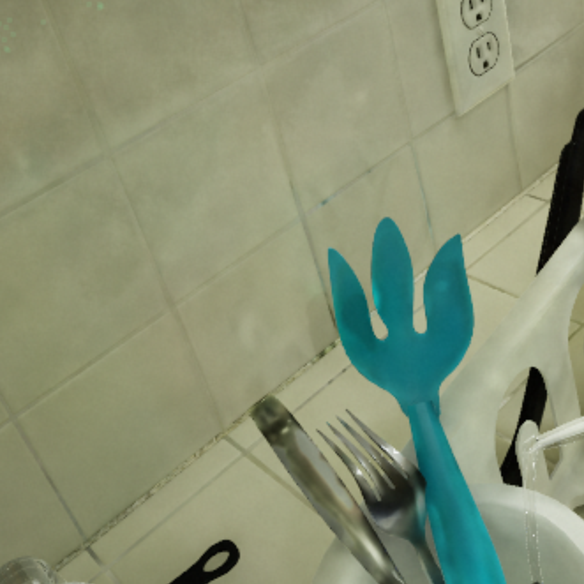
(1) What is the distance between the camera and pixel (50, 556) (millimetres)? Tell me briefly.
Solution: Looks like 559 mm.
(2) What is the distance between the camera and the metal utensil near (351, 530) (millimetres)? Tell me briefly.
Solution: Maybe 374 mm.
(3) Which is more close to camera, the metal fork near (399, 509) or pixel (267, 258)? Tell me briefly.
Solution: It's the metal fork near (399, 509).
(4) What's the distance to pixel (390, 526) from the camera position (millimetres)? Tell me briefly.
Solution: Somewhere near 376 mm.
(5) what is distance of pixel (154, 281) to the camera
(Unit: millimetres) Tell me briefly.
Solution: The depth is 535 mm.
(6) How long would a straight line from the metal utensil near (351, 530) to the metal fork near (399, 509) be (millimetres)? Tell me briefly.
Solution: About 22 mm.
